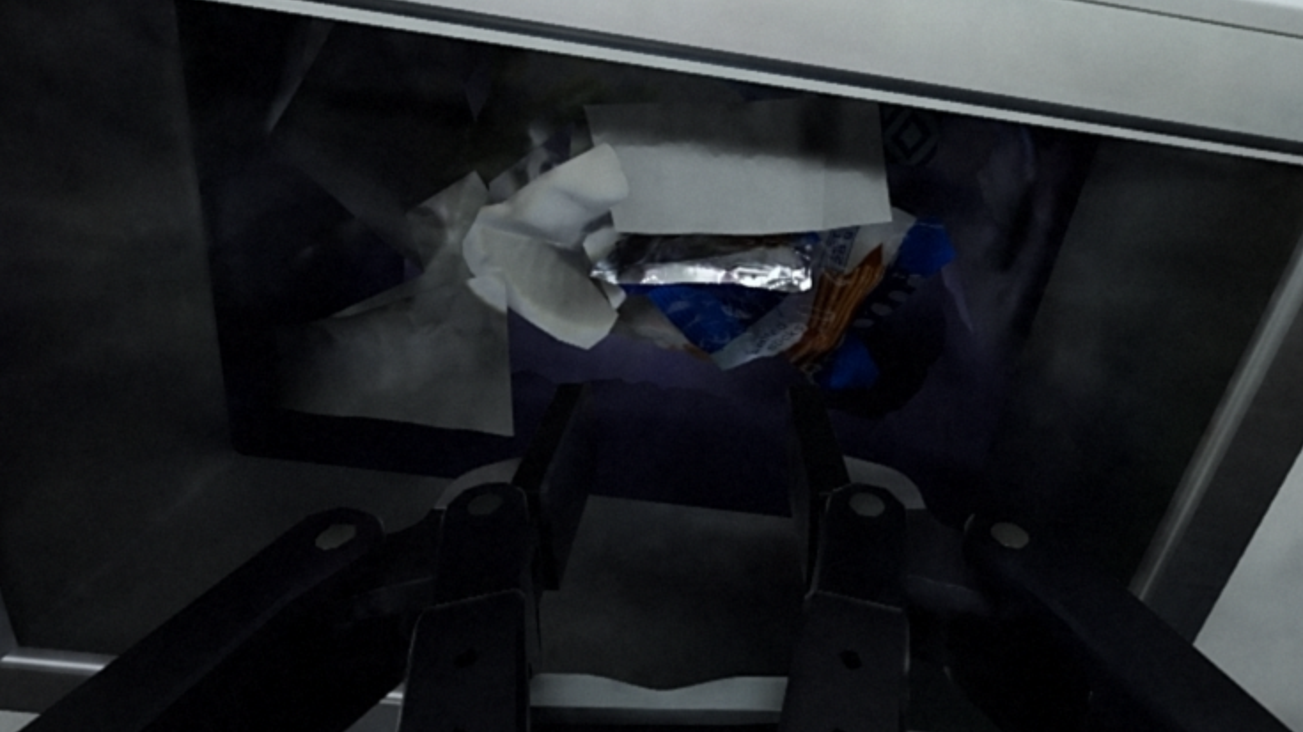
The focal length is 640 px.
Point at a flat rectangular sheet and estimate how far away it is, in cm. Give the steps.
Location: (807, 171)
Edge pixels: (622, 171), (884, 162)
Size in the image = √((884 − 622)² + (171 − 162)²) = 262 px
True size ≈ 10.6 cm
Depth = focal length × true size / size in the image = 640 × 10.6 / 262 = 25.9 cm
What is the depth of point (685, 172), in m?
0.255
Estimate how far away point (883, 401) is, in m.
0.456
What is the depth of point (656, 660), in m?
0.172
